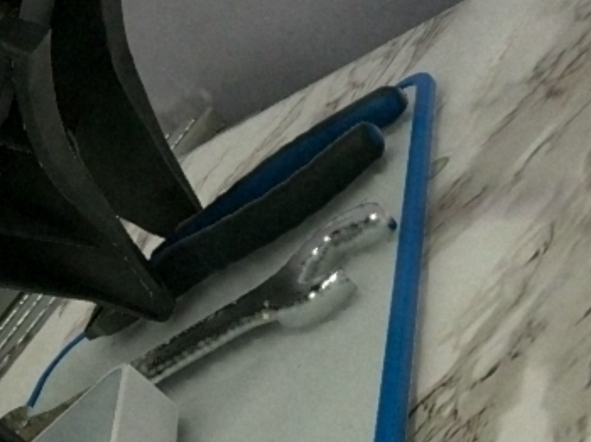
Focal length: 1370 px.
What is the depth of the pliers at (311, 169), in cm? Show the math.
Actual span ≈ 10.8 cm
Edges: (165, 279), (408, 97)
Span in pixels = √((408 − 165)² + (279 − 97)²) = 304 px
Depth = focal length × actual span / span in pixels = 1370 × 10.8 / 304 = 48.7 cm
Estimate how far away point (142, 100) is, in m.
0.512
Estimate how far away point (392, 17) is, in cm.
64.0
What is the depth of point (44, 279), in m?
0.500
